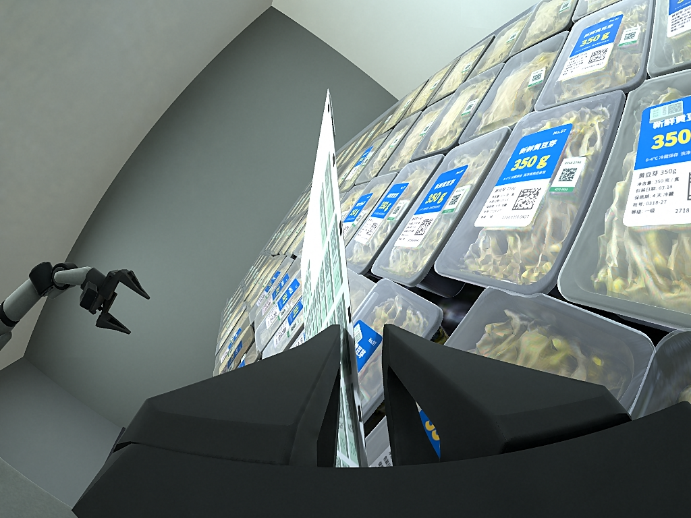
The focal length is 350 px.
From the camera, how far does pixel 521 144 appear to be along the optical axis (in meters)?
0.255

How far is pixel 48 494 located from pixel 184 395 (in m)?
0.635

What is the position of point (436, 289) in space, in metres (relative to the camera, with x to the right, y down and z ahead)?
(0.079, 0.027, 0.295)

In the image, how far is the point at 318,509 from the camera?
22 mm

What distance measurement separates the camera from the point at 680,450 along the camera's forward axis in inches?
0.78

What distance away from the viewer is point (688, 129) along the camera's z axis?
0.111 m

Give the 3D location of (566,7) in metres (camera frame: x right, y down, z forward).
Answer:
(0.298, -0.339, 0.312)

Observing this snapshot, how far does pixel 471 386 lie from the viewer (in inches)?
1.60

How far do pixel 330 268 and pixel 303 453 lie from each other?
0.313ft

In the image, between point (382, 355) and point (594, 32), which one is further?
point (594, 32)

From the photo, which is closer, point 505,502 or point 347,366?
point 505,502

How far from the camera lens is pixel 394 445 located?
80 mm

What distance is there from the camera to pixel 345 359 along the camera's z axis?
0.101 m

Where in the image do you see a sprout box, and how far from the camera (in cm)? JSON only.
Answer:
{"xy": [595, 65], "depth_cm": 20.9}

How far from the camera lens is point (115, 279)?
60.0 cm

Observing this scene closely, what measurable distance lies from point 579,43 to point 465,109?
192 millimetres

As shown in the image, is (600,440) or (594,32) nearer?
(600,440)
